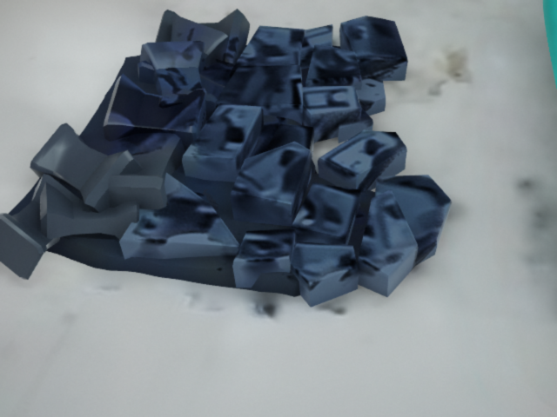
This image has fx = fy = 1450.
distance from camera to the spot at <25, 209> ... 25.7 in
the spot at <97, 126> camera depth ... 27.1 in
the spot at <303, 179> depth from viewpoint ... 26.6 in
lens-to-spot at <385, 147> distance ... 27.5 in
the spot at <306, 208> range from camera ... 26.4 in
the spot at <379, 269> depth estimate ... 25.5 in
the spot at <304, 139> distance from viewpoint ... 27.4 in
